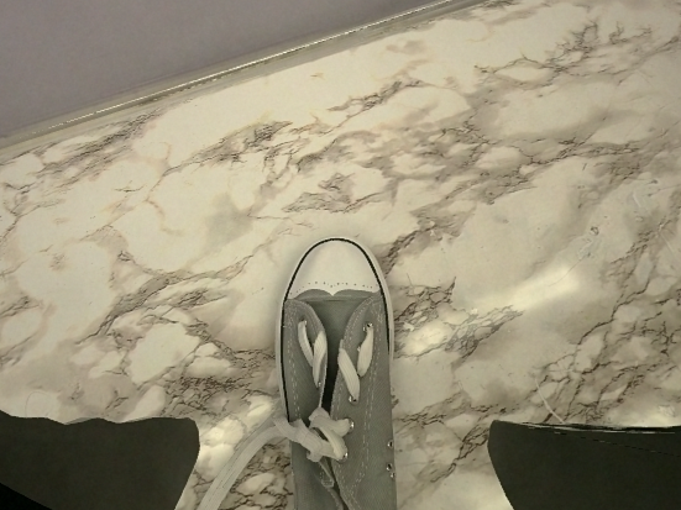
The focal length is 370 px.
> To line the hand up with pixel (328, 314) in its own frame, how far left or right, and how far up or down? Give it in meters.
left: 0.009; down: 0.046
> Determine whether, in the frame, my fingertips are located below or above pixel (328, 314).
below
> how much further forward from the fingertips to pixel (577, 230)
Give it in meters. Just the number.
0.224
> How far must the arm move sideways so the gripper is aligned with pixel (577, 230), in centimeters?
right: 20.8
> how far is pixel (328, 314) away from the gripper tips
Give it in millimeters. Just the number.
154
